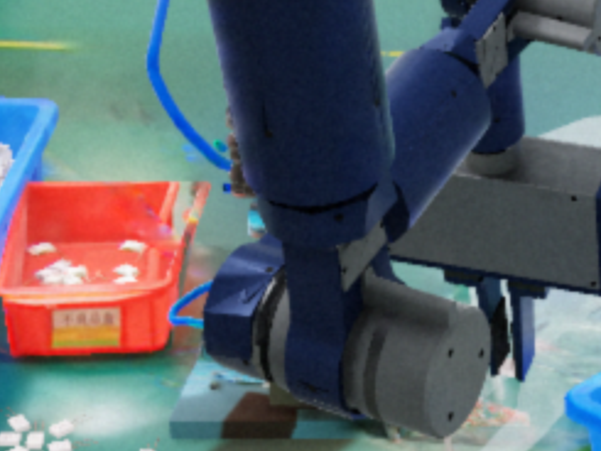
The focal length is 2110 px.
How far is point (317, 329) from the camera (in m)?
0.949
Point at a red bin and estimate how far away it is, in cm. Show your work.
Pixel: (165, 212)
Opposite edges: (0, 268), (188, 268)
Apparent span = 188 - 0 = 188 px
True span ~ 14.4 cm
Distance from the camera = focal length * true span / apparent span = 2110 * 14.4 / 188 = 161.6 cm
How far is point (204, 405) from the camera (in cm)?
152.0
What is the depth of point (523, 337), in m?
1.368
